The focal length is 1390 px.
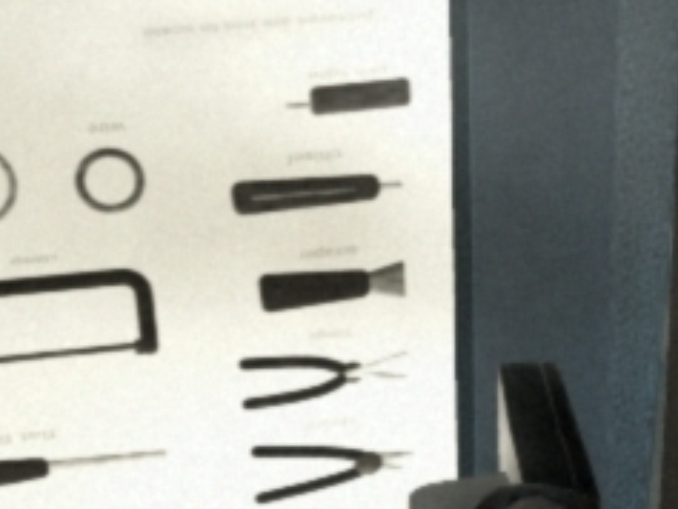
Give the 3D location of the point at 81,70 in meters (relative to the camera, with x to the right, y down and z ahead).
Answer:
(-0.039, -0.028, 0.213)

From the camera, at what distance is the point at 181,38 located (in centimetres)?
21.4

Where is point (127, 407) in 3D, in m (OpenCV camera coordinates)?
(-0.036, 0.026, 0.232)

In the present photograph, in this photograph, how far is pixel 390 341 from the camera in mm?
237

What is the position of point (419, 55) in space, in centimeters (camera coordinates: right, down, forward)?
(1.3, -3.1, 22.1)

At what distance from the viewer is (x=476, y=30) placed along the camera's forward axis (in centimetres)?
22.2

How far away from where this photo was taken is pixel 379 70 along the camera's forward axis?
221 millimetres

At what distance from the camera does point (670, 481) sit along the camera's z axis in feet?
1.184

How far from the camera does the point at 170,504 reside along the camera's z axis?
0.239 metres

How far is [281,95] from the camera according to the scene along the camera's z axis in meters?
0.219

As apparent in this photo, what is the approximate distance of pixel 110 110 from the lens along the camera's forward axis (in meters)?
0.215

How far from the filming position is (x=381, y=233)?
0.755ft
